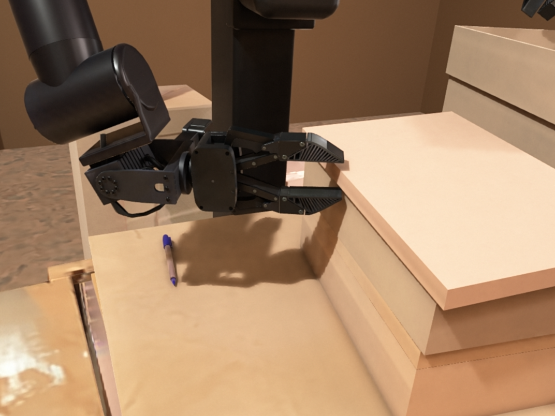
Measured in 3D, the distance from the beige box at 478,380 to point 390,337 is 3.6 inches.
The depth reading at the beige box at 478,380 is 18.4 inches.
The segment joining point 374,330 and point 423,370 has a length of 3.4 inches.
